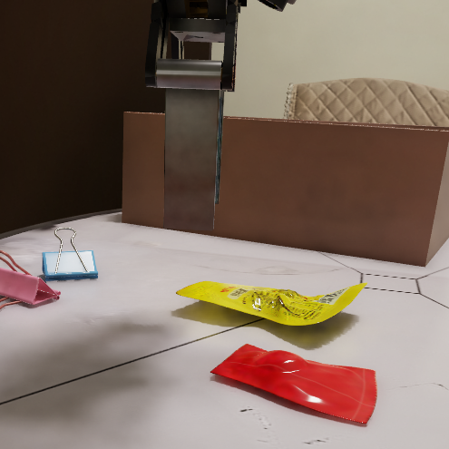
closer to camera: the red candy wrapper or the pink binder clip @ (21,292)?
red candy wrapper
How long is the red candy wrapper, measured along its longest visible side (cm)? Just the number.
7.8
What is the distance between the camera and the yellow snack packet (cm)? Just the number.
39.8
